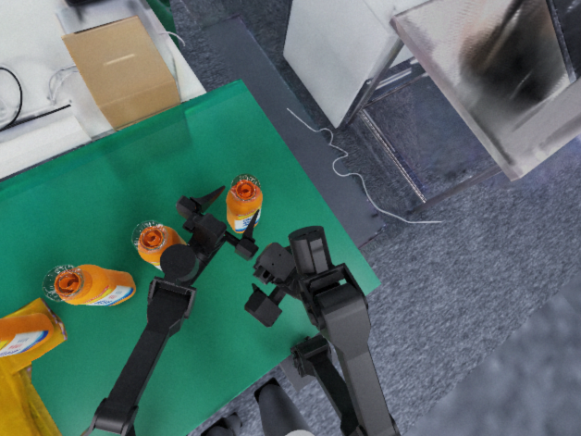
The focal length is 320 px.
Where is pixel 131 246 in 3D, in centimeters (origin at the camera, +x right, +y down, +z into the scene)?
(-42.7, 7.6, 88.2)

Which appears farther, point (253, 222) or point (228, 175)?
point (228, 175)

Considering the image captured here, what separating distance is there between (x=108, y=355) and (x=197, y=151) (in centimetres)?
58.5

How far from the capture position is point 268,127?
3.402 ft

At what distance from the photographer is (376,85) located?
1.567 metres

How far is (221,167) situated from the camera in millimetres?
978

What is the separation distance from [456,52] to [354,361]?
4.191ft

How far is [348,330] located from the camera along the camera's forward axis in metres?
0.434

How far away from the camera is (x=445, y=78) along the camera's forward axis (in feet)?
3.881

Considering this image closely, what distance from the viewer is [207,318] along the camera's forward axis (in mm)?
868

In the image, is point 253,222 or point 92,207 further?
point 92,207

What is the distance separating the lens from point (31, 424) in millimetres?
753

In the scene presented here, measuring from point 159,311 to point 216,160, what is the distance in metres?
0.527

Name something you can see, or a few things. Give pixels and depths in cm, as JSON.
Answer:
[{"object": "orange bottle", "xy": [34, 327], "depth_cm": 72.2}, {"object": "brown cardboard box", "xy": [130, 83], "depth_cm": 87.7}, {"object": "long white box", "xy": [52, 142], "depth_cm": 87.2}]

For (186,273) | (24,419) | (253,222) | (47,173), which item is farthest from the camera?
(47,173)

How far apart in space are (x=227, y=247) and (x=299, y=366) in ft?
1.206

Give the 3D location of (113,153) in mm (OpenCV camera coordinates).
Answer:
(-509, -187, 937)

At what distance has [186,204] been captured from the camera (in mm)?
643
